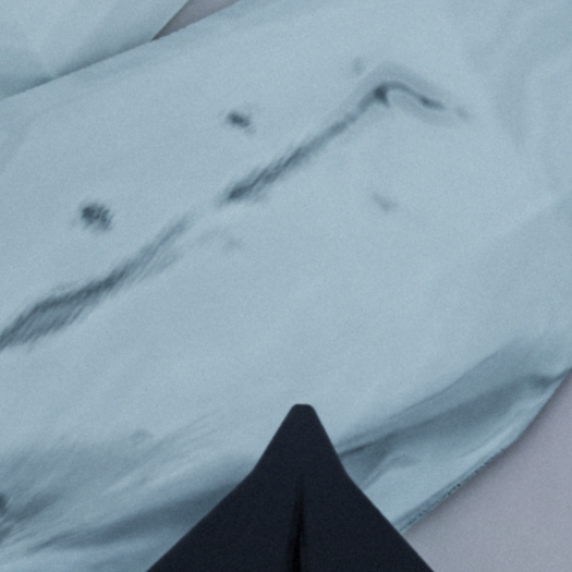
Operator: How far is point <59, 338> from me, looking through this camera, in centimetres? Tell me briefly.
Robot: Looks like 20 centimetres.
Operator: Is point <186, 257> less than 9.2 centimetres from the camera? Answer yes or no.
Robot: No.
Operator: What's the camera's distance to point <185, 449>, in centimetres? Tell me briefly.
Robot: Looks like 19 centimetres.
Operator: From the camera, how far is point <420, 489>, in centimetres? Tell me briefly.
Robot: 23 centimetres, roughly.
Operator: If I'm looking through this camera, how far away is point <423, 272>, in centimetres? Tell me briefly.
Robot: Close to 22 centimetres.
Operator: Kindly provide the distance between point <233, 246> and point <420, 489>. [centimetres] Tell me briefly.
Robot: approx 14 centimetres
Operator: i need the depth for point <350, 185>
[centimetres] Tell me briefly.
Robot: About 23 centimetres from the camera.
